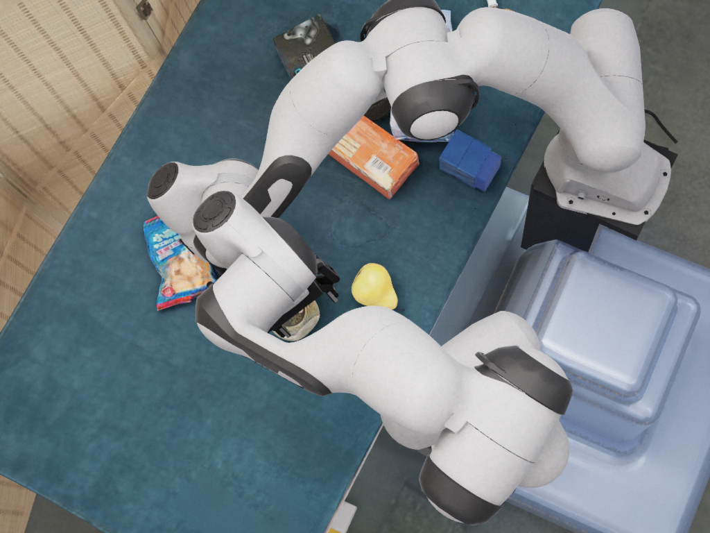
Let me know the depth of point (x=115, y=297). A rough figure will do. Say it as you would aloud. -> Two hundred eleven centimetres
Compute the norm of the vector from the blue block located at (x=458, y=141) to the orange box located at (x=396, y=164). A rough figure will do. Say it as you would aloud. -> Twelve centimetres
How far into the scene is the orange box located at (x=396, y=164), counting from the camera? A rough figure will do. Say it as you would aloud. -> Two hundred six centimetres
